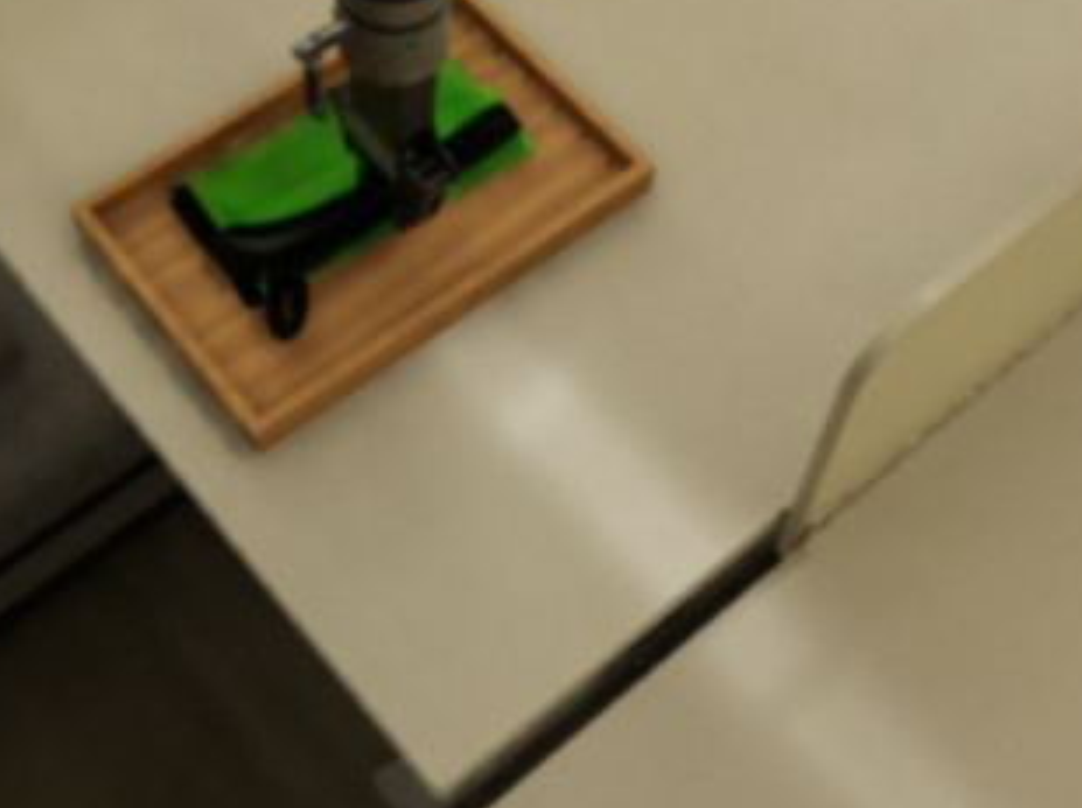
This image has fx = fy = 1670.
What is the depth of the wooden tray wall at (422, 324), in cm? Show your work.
Actual span ≈ 28.3 cm
Endpoints: (249, 442), (644, 176)
Span in the image = √((644 - 249)² + (442 - 176)²) = 476 px
Depth = focal length × actual span / span in the image = 1670 × 28.3 / 476 = 99.3 cm
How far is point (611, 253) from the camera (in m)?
0.991
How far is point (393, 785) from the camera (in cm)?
163.3
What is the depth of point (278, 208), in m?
0.981
